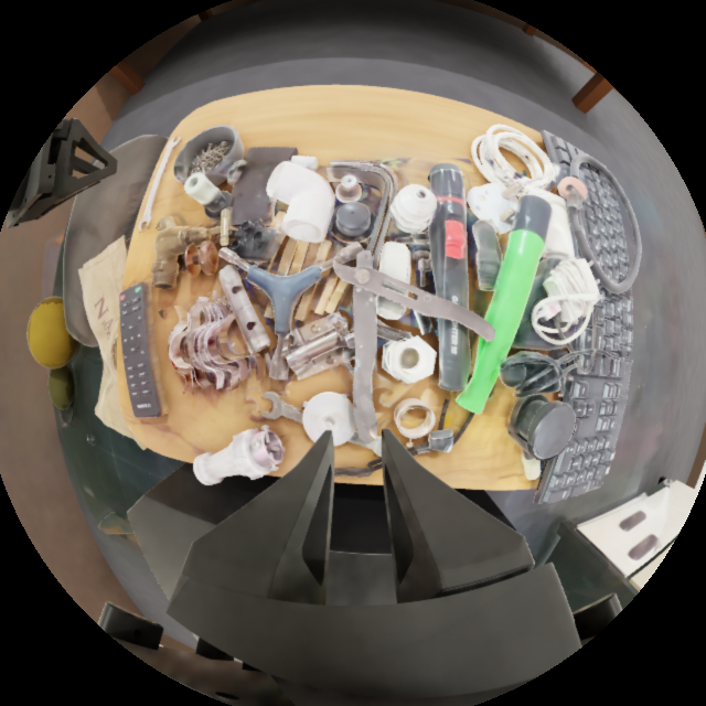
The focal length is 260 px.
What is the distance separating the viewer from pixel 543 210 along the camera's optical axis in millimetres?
144

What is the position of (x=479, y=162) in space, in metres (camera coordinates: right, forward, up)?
(0.124, 0.183, 0.187)

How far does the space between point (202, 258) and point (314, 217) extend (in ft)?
0.316

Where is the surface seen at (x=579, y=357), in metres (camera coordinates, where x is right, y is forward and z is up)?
(0.216, 0.178, -0.005)

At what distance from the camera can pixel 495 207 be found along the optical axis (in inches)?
6.80

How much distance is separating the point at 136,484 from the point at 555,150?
42.84 inches

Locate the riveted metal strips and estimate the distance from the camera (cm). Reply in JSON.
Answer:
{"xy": [362, 319], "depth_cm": 17.6}

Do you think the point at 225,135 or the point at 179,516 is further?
the point at 179,516

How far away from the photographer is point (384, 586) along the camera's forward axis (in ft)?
0.707

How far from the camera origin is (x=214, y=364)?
0.622 feet

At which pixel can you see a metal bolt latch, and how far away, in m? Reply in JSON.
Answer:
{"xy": [305, 360], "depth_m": 0.188}

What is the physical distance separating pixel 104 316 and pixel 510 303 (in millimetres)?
602

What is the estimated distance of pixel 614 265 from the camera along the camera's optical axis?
0.168 metres

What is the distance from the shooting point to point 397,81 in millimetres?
395

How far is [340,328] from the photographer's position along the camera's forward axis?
19.8 centimetres

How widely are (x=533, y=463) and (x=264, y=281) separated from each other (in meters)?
0.287

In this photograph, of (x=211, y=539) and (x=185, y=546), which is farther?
(x=185, y=546)

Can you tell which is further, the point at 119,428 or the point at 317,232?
the point at 119,428

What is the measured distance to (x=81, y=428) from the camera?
0.470 metres
